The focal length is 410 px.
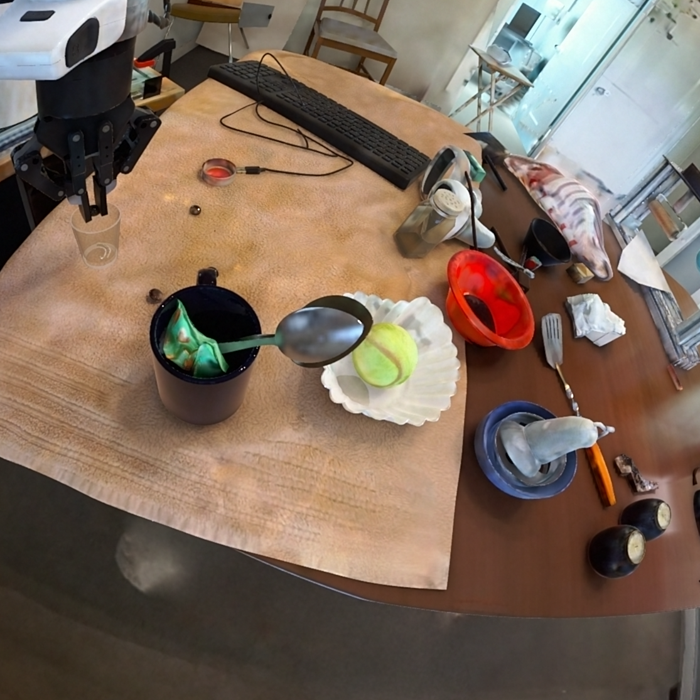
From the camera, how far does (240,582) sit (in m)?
0.919

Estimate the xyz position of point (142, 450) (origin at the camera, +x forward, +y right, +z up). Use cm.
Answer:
(30.4, -17.3, -8.4)

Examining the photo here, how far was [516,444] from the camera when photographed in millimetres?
380

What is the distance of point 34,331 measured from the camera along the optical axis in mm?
308

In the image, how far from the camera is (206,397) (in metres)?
0.278

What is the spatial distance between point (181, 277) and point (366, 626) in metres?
1.035

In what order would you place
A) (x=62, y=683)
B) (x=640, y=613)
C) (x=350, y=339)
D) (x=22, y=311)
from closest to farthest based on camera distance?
(x=350, y=339) → (x=22, y=311) → (x=640, y=613) → (x=62, y=683)

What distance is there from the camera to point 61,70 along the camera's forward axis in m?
0.136

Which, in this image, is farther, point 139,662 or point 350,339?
point 139,662

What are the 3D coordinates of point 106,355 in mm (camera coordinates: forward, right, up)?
(329, -223, -5)

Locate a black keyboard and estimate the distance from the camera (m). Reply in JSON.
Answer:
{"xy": [366, 149], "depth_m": 0.597}

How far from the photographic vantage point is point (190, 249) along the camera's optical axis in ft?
1.363

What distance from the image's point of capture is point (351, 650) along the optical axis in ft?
2.975

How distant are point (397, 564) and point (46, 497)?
3.304 ft

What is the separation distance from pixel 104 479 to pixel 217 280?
0.748ft

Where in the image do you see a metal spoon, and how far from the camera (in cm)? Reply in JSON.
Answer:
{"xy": [309, 333], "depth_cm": 23.5}

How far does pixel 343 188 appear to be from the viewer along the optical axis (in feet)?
1.825

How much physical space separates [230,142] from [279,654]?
1.140 meters

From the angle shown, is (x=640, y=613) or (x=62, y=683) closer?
(x=640, y=613)
